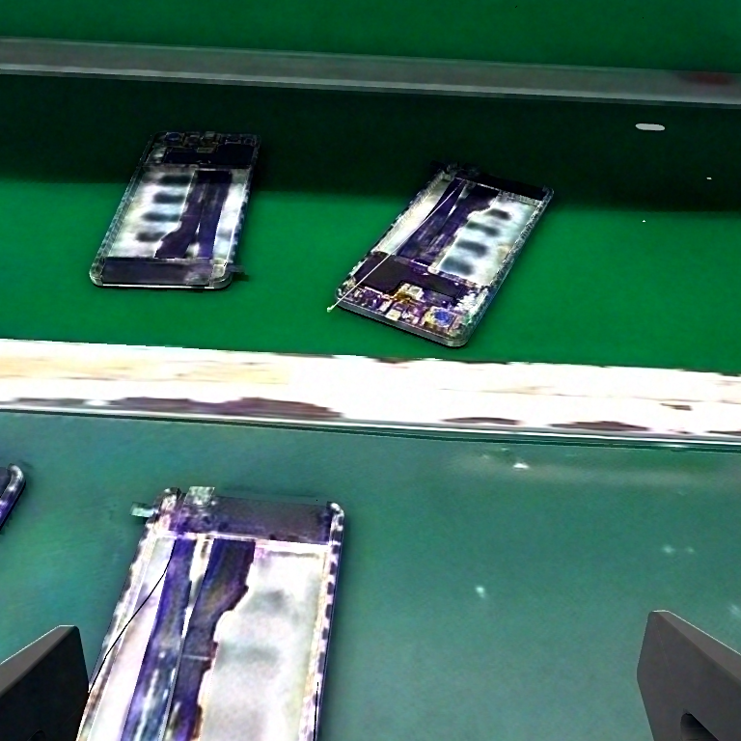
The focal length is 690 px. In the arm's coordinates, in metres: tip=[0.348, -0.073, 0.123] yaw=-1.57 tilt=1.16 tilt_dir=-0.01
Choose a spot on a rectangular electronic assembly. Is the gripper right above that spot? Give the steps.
Rectangular electronic assembly: at (178, 215)
Going straight down, the gripper lands: below the image
Error right in the image ≈ -0.109 m
Error up in the image ≈ 0.310 m
Image right, in the arm's axes = (cos(yaw), sin(yaw)) = (cos(-1.57), sin(-1.57)) = (0.001, -1.000)
Image up, in the arm's axes = (-sin(yaw), cos(yaw)) = (1.000, 0.001)
Move = error right * image right + error up * image up = -0.109 * (0.001, -1.000) + 0.310 * (1.000, 0.001) = (0.310, 0.109) m
Goal = tip + move = (0.348, -0.073) + (0.310, 0.109) = (0.658, 0.036) m
Distance to move = sqrt(0.310^2 + 0.109^2) = 0.329 m
Lined up (within 0.02 m)? 0.329 >= 0.02, so no
